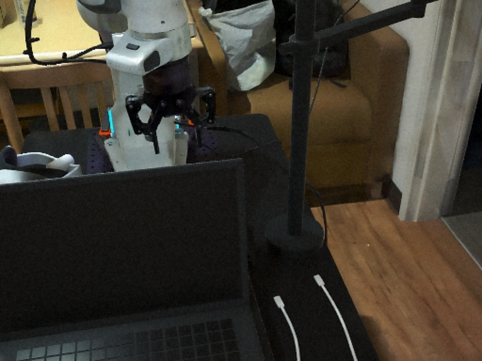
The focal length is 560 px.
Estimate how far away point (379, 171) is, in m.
2.294
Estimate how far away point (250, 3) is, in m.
2.163
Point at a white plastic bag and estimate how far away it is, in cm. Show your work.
Pixel: (244, 52)
Endpoints: (236, 9), (244, 90)
Apparent size = √((244 − 236)² + (90 − 9)²) = 81 px
True size ≈ 30.4 cm
Depth = focal length × true size ÷ apparent size = 560 × 30.4 ÷ 81 = 210.2 cm
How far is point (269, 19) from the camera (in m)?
2.123
